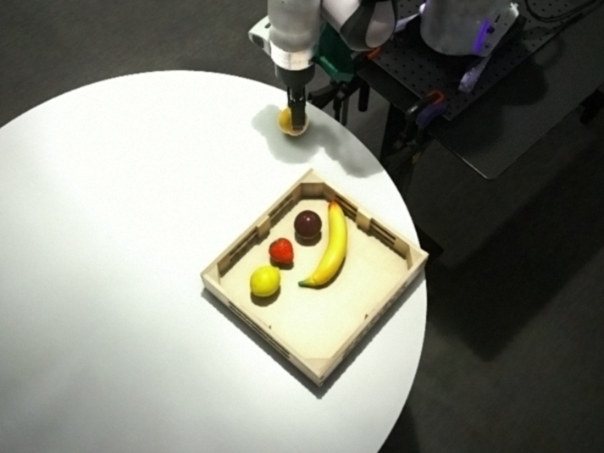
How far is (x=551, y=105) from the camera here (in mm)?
1403

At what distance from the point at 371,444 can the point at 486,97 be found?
0.760m

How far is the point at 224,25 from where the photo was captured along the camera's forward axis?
255.1cm

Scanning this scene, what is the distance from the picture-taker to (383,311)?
3.900 feet

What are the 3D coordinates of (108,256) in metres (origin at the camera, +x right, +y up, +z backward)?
(-0.367, -0.056, -1.254)

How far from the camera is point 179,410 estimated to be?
44.04 inches

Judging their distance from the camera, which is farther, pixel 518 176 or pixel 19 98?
pixel 19 98

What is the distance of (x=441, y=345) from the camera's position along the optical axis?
1.944 meters

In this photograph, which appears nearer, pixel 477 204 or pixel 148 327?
pixel 148 327

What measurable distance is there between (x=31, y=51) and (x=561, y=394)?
7.138 feet

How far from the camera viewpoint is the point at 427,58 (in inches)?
56.96

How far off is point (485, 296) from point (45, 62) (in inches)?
70.31

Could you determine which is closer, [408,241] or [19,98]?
[408,241]

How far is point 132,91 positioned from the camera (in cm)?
144.2

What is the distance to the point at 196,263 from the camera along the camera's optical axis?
1247 millimetres

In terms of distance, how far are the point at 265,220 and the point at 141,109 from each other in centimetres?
41.2

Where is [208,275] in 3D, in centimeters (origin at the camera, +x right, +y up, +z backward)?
(-16.5, -8.7, -117.7)
